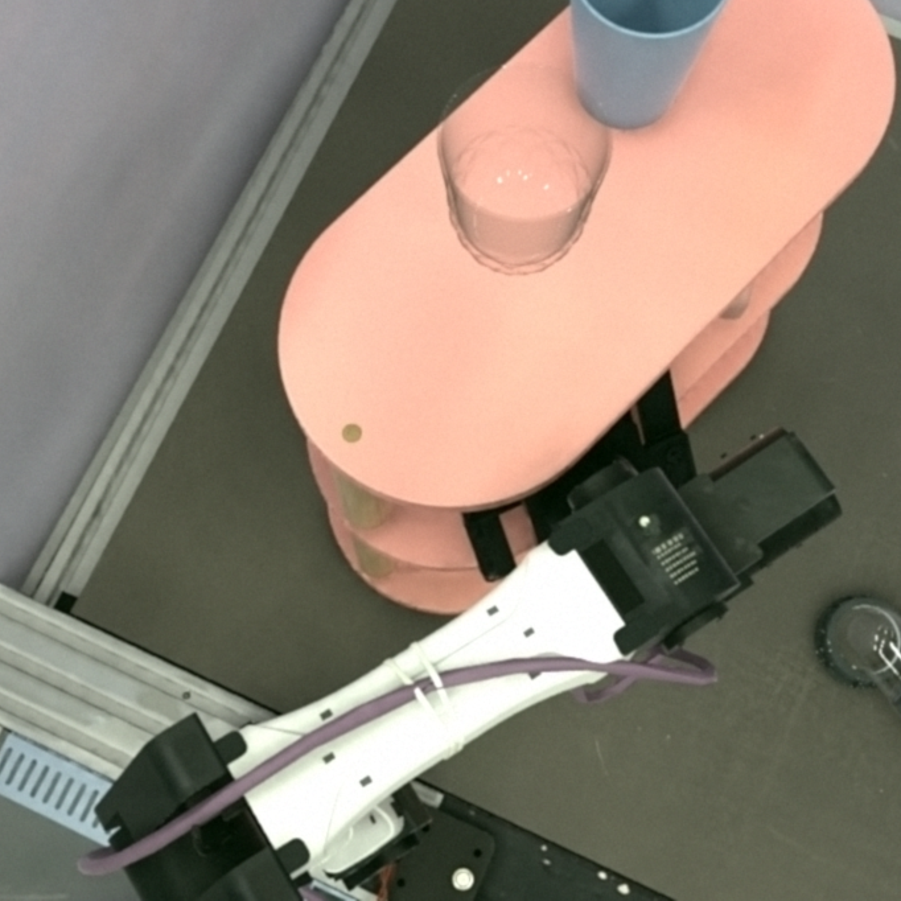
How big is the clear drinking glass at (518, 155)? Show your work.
Real span ≈ 10.6 cm
Endpoints: (476, 261), (554, 67)
Span in the image = √((554 - 476)² + (261 - 67)²) = 209 px
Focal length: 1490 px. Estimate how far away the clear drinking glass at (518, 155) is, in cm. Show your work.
Distance from the camera = focal length × real span / span in the image = 1490 × 10.6 / 209 = 75.6 cm
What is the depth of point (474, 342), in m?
0.779
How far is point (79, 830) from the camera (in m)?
1.046
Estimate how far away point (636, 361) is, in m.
0.776
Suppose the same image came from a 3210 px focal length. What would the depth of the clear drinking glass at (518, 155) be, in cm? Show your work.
Distance from the camera = focal length × real span / span in the image = 3210 × 10.6 / 209 = 162.8 cm
